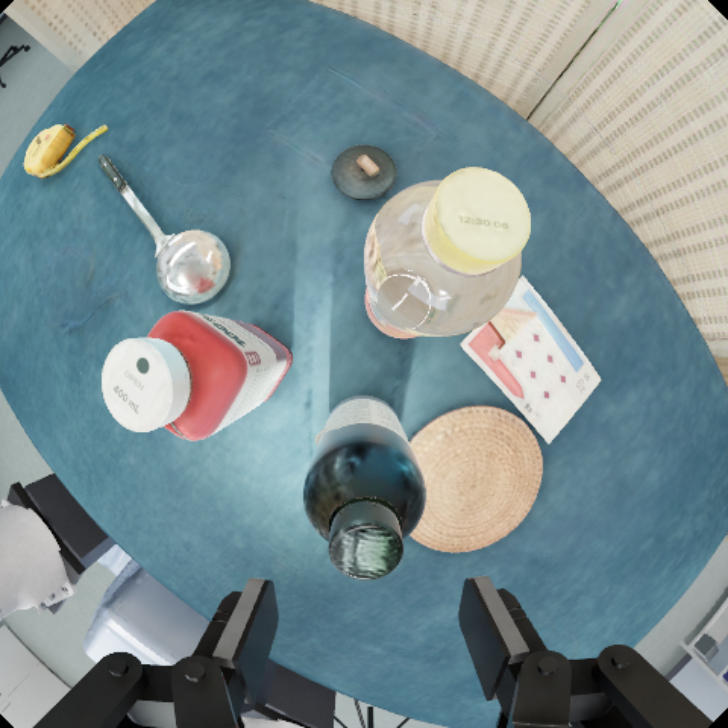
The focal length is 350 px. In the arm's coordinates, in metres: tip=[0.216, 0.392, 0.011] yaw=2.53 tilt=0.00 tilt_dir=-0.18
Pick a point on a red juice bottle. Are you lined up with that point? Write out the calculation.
Red juice bottle: at (244, 370)
Spot straight below the gripper: (368, 562)
Gap right in the image ≈ -0.063 m
Gap up in the image ≈ 0.068 m
Image right, in the arm's axes = (cos(yaw), sin(yaw)) = (cos(2.53), sin(2.53)) = (-0.819, 0.574)
Image up, in the arm's axes = (-sin(yaw), cos(yaw)) = (-0.574, -0.819)
Move = gap right * image right + gap up * image up = -0.063 * (-0.819, 0.574) + 0.068 * (-0.574, -0.819) = (0.013, -0.092) m
Target = tip + move = (0.216, 0.392) + (0.013, -0.092) = (0.229, 0.300) m
Length of the move = sqrt(0.013^2 + (-0.092)^2) = 0.093 m
Lined up (within 0.02 m)? 0.093 >= 0.02, so no
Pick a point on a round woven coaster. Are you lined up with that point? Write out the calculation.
Round woven coaster: at (467, 501)
Spot straight below the gripper: (368, 562)
Gap right in the image ≈ 0.100 m
Gap up in the image ≈ -0.069 m (as if seen from straight overhead; perspective puts the point's pixel above the landing spot)
Image right, in the arm's axes = (cos(yaw), sin(yaw)) = (cos(2.53), sin(2.53)) = (-0.819, 0.574)
Image up, in the arm's axes = (-sin(yaw), cos(yaw)) = (-0.574, -0.819)
Move = gap right * image right + gap up * image up = 0.100 * (-0.819, 0.574) + (-0.069) * (-0.574, -0.819) = (-0.042, 0.114) m
Target = tip + move = (0.216, 0.392) + (-0.042, 0.114) = (0.174, 0.506) m
Length of the move = sqrt((-0.042)^2 + 0.114^2) = 0.121 m
Lined up (within 0.02 m)? 0.121 >= 0.02, so no
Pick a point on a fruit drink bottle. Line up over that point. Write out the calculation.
Fruit drink bottle: at (404, 288)
Spot straight below the gripper: (368, 562)
Gap right in the image ≈ 0.012 m
Gap up in the image ≈ 0.103 m
Image right, in the arm's axes = (cos(yaw), sin(yaw)) = (cos(2.53), sin(2.53)) = (-0.819, 0.574)
Image up, in the arm's axes = (-sin(yaw), cos(yaw)) = (-0.574, -0.819)
Move = gap right * image right + gap up * image up = 0.012 * (-0.819, 0.574) + 0.103 * (-0.574, -0.819) = (-0.069, -0.077) m
Target = tip + move = (0.216, 0.392) + (-0.069, -0.077) = (0.147, 0.315) m
Length of the move = sqrt((-0.069)^2 + (-0.077)^2) = 0.103 m
Already lined up (within 0.02 m)? 0.103 >= 0.02, so no
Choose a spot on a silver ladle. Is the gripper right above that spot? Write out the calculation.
Silver ladle: at (199, 260)
Spot straight below the gripper: (368, 562)
Gap right in the image ≈ -0.142 m
Gap up in the image ≈ 0.156 m
Image right, in the arm's axes = (cos(yaw), sin(yaw)) = (cos(2.53), sin(2.53)) = (-0.819, 0.574)
Image up, in the arm's axes = (-sin(yaw), cos(yaw)) = (-0.574, -0.819)
Move = gap right * image right + gap up * image up = -0.142 * (-0.819, 0.574) + 0.156 * (-0.574, -0.819) = (0.027, -0.209) m
Target = tip + move = (0.216, 0.392) + (0.027, -0.209) = (0.243, 0.183) m
Length of the move = sqrt(0.027^2 + (-0.209)^2) = 0.211 m
Lined up (within 0.02 m)? 0.211 >= 0.02, so no
